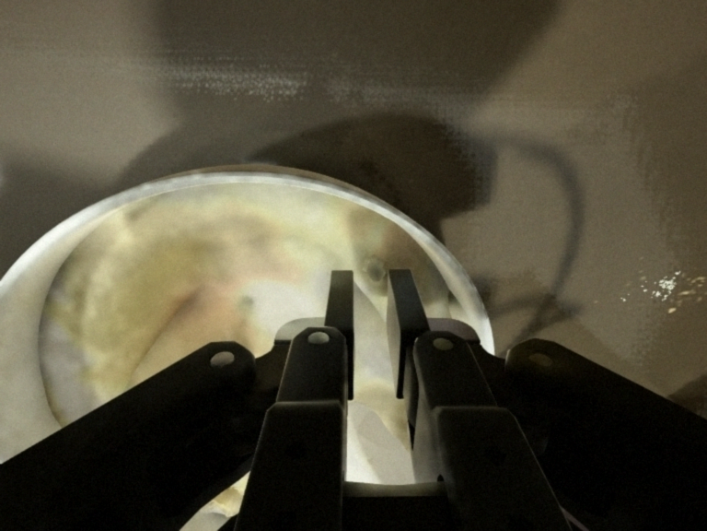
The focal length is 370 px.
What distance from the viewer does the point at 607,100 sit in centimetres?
17.1

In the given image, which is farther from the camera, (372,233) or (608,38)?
(608,38)

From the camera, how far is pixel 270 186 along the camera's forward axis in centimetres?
11.2

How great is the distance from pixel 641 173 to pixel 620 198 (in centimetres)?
1.5

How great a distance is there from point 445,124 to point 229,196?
0.102 m

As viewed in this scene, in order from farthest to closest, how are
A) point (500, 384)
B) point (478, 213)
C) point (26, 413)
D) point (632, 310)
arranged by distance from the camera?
point (632, 310), point (478, 213), point (26, 413), point (500, 384)

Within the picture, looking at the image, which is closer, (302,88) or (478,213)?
(302,88)

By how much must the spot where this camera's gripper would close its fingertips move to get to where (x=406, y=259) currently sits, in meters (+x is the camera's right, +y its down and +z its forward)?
(0.013, -0.013, 0.010)

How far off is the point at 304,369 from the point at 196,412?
0.020m

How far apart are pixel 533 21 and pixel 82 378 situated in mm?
223

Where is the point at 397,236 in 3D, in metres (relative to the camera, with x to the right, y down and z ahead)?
(0.015, -0.010, 0.129)

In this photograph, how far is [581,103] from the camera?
0.556 feet

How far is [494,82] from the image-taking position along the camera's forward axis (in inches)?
6.27

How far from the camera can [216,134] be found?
149 millimetres

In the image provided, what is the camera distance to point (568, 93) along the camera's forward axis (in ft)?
0.547

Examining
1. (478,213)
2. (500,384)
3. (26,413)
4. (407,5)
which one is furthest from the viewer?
(478,213)

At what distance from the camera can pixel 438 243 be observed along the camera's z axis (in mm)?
107

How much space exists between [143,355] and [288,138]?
106mm

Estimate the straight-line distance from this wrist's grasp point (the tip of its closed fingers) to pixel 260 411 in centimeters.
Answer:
5.8

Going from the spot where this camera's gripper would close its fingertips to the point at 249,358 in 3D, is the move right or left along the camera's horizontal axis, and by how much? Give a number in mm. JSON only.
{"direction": "left", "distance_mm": 26}

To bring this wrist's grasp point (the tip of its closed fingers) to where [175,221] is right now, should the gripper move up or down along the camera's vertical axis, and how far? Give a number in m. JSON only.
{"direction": "up", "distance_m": 0.024}

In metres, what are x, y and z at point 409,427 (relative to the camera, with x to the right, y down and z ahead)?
(0.013, 0.038, 0.086)

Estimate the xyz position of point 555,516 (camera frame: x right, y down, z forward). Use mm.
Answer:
(22, 28, 41)

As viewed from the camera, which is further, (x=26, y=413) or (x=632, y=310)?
(x=632, y=310)

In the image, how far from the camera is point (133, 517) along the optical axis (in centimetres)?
5.8

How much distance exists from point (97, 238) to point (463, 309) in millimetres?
122

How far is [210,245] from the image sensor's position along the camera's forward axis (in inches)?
5.16
